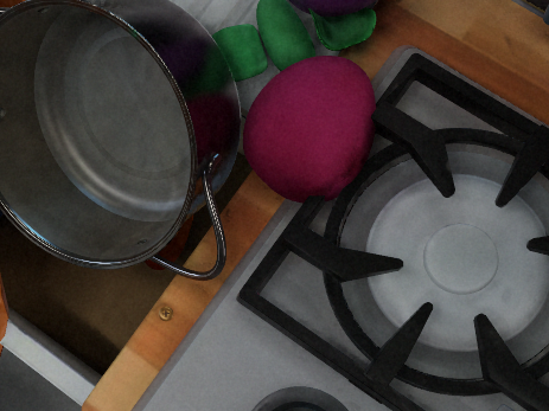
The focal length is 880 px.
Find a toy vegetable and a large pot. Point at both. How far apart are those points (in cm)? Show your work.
Toy vegetable: at (300, 135), depth ≈ 37.8 cm
Large pot: at (63, 133), depth ≈ 48.2 cm
Offset across the image ≈ 11.3 cm
Depth offset = 48.2 - 37.8 = 10.4 cm
Total distance = √(offset across the image² + depth offset²) = √(11.3² + 10.4²) = 15.4 cm
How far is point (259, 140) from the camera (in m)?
0.391
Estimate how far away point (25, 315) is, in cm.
50.2
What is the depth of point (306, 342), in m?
0.375
